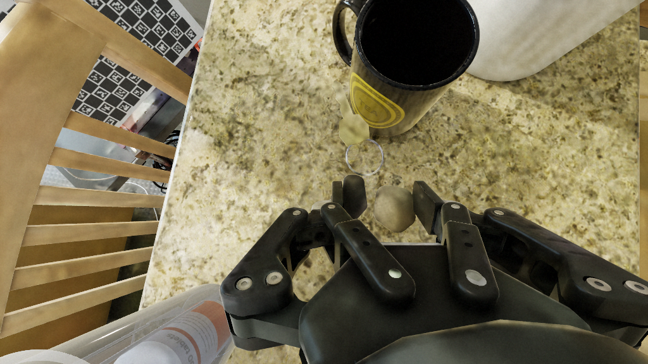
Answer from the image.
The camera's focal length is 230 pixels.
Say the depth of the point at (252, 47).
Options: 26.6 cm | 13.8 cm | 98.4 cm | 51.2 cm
26.6 cm
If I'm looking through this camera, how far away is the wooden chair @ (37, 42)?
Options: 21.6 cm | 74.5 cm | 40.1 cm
21.6 cm
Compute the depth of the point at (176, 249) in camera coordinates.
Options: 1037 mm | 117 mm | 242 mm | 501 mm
242 mm
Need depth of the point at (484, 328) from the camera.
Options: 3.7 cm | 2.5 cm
3.7 cm
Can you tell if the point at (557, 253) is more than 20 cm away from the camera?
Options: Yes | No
No
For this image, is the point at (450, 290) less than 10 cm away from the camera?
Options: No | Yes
Yes
